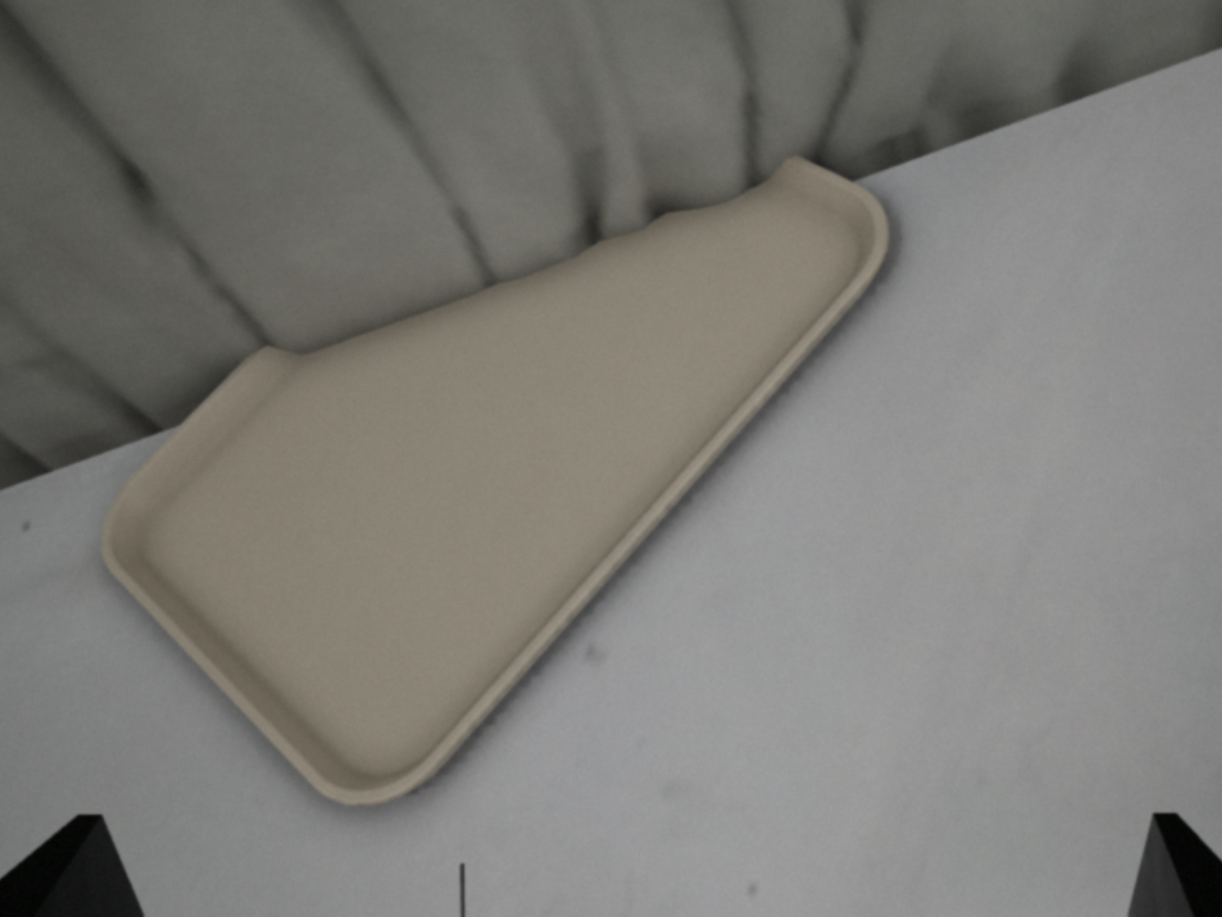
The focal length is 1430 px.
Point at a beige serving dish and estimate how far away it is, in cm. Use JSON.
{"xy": [455, 463], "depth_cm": 48.0}
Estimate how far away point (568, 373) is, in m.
0.48
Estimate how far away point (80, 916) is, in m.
0.09
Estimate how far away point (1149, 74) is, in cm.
48.0
